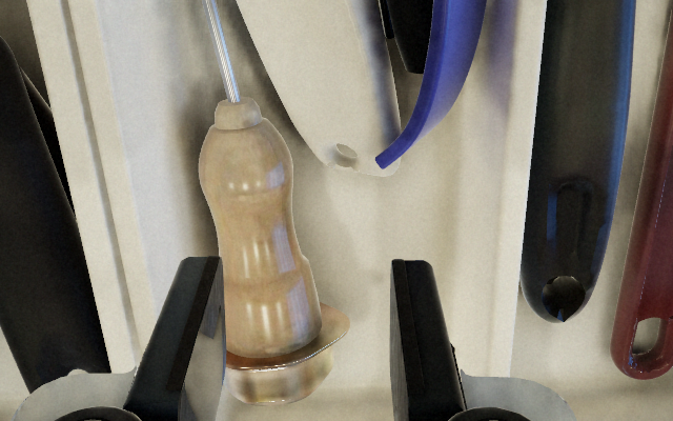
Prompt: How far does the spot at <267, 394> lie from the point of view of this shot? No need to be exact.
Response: Estimated at 20 cm.

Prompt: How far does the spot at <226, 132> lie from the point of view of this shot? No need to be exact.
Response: Estimated at 18 cm.

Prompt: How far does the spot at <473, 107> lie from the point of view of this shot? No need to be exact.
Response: Estimated at 18 cm.

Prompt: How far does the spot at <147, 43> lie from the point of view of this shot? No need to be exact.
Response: Estimated at 17 cm.

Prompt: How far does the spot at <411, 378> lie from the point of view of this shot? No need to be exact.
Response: Estimated at 8 cm.

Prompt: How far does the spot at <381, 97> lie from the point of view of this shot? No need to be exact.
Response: Estimated at 18 cm.

